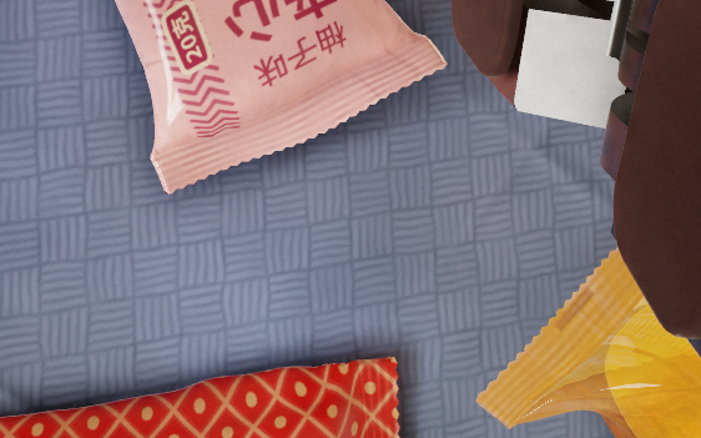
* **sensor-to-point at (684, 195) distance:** 7.2 centimetres
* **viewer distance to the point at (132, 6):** 16.2 centimetres
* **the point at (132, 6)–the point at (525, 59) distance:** 8.6 centimetres
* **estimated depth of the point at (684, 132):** 7.2 centimetres
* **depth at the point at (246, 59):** 16.2 centimetres
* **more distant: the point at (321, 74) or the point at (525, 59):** The point at (321, 74)
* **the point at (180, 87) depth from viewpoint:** 16.3 centimetres
